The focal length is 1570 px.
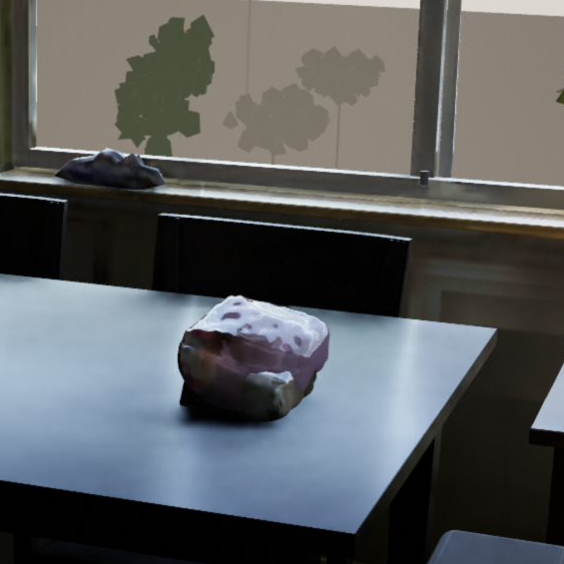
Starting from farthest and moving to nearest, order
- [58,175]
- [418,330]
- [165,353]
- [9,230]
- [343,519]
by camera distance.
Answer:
[58,175] → [9,230] → [418,330] → [165,353] → [343,519]

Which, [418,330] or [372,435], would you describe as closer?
[372,435]

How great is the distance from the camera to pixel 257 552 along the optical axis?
1.666 metres

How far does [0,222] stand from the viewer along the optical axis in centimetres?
271.9

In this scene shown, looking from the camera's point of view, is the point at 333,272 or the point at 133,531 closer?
the point at 133,531

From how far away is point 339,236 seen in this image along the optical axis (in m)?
2.517

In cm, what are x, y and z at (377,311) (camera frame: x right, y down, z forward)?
(15.2, 4.7, 248.4)

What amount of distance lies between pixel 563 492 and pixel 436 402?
0.643 feet

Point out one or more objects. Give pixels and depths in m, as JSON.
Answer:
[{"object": "crumpled cloth", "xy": [115, 169], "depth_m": 3.058}]

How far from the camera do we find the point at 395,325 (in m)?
2.417

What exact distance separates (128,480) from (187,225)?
939 mm

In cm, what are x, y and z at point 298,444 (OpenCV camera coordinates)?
(2.0, 19.1, 184.0)

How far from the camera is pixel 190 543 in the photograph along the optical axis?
67.41 inches

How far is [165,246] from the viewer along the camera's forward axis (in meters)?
2.588

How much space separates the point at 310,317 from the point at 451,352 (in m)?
0.300

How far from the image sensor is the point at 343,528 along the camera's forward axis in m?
1.588

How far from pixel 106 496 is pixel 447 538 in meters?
0.401

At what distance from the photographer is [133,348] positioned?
2.224 meters
